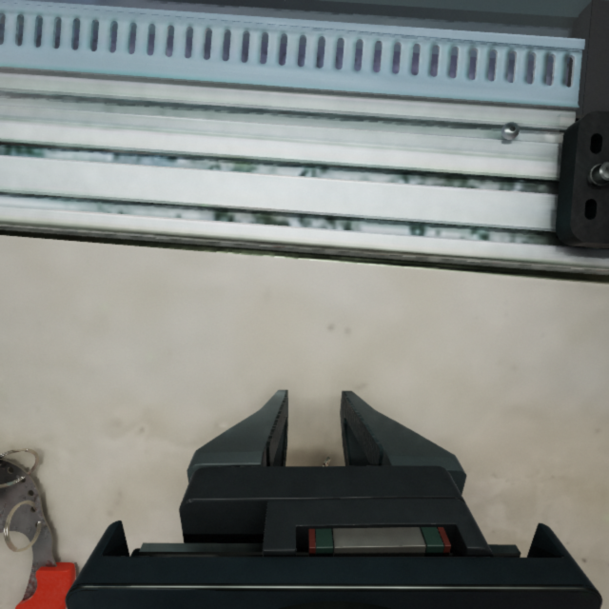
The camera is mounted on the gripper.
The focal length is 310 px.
nearer of point (304, 345) and point (377, 422): point (377, 422)
depth to point (182, 153) (cm): 18.2
point (604, 149) depth value (cm): 16.4
point (11, 159) camera range (cm): 18.3
point (499, 401) depth from viewpoint (cm): 18.1
point (377, 422) ↔ point (499, 401) distance (cm): 11.4
